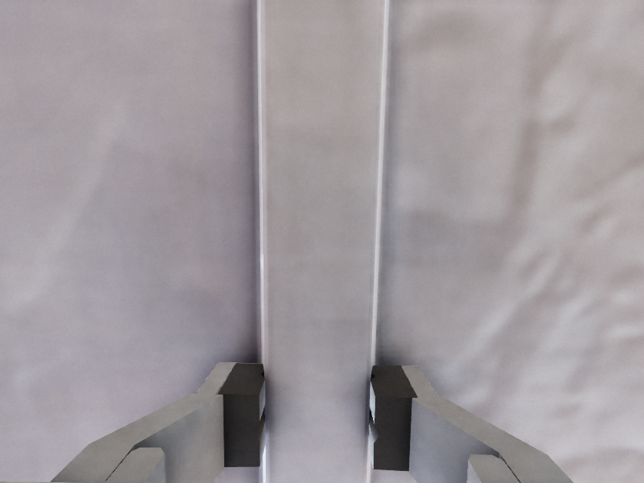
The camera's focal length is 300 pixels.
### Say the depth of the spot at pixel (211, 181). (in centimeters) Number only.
8

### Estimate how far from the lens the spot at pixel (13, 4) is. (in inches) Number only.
3

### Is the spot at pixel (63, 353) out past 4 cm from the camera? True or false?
true

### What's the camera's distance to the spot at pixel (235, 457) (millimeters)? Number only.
68

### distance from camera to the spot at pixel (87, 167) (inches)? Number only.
3

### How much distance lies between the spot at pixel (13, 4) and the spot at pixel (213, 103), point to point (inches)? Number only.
2

